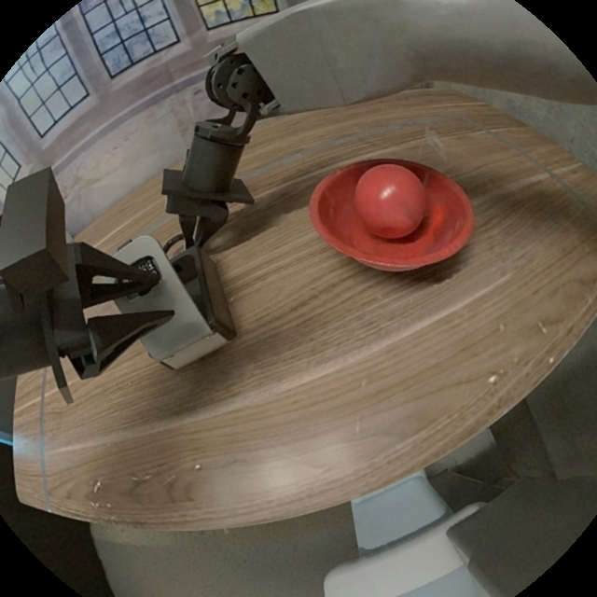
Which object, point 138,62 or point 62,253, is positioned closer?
point 62,253

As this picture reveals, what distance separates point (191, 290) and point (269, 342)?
13.0 cm

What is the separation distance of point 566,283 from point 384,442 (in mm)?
279

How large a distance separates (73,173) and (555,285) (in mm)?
971

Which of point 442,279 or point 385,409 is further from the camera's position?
point 442,279

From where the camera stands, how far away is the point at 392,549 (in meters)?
0.24

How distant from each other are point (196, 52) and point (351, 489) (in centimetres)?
75.8

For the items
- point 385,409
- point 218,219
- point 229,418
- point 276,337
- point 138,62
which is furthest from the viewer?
point 138,62

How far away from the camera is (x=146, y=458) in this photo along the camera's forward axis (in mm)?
196

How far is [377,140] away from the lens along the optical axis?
387 millimetres

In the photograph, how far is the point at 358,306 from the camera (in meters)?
0.23

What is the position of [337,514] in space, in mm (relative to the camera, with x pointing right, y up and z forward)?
(153, -852, 739)

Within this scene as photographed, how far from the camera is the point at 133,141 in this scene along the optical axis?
0.45 meters

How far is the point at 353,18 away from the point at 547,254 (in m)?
0.32

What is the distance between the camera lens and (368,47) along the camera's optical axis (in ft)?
0.33

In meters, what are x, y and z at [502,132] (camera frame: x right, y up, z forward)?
(0.456, 0.371, 0.350)

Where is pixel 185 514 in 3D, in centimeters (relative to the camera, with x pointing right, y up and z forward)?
(-10.7, -20.3, 16.1)

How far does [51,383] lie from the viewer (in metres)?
0.28

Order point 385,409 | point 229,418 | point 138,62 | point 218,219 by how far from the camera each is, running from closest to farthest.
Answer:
point 385,409
point 229,418
point 218,219
point 138,62

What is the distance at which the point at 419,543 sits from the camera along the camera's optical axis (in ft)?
0.75

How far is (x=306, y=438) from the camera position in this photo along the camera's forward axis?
7.22 inches

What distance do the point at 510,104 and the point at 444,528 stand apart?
3.207ft
